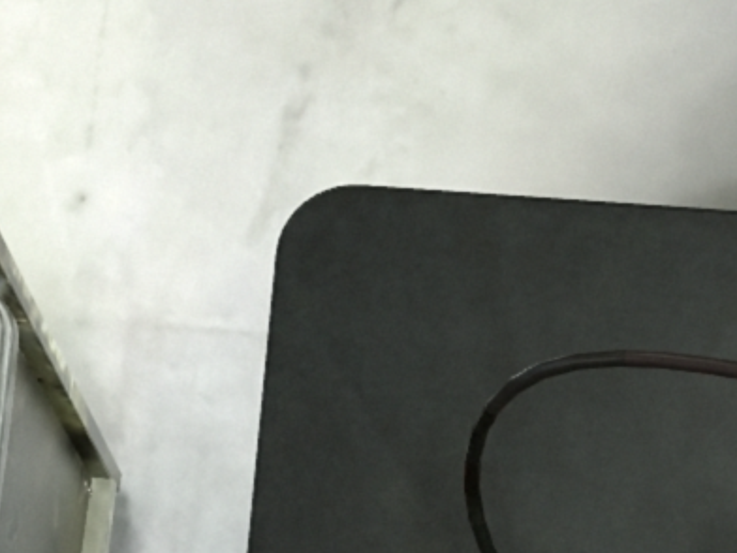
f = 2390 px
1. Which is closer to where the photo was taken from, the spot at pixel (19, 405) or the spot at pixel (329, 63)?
The spot at pixel (19, 405)
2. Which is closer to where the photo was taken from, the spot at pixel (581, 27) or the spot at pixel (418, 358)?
The spot at pixel (418, 358)
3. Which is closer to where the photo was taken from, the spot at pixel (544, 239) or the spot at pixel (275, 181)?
The spot at pixel (544, 239)
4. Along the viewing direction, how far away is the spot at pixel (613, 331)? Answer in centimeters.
61.1 cm
